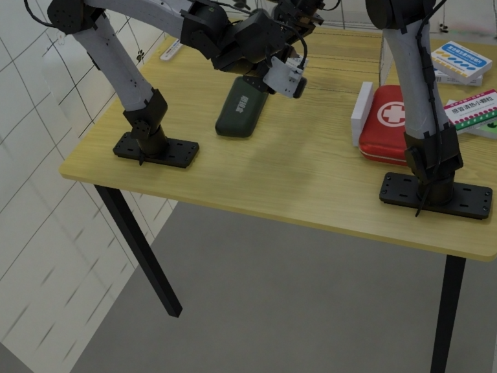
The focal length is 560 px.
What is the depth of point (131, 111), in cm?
115.0
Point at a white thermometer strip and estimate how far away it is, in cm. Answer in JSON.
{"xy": [165, 54], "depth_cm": 154.3}
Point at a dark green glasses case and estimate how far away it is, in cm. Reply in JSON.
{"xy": [239, 100], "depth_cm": 130.2}
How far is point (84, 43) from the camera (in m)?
1.047
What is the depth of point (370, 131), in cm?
114.7
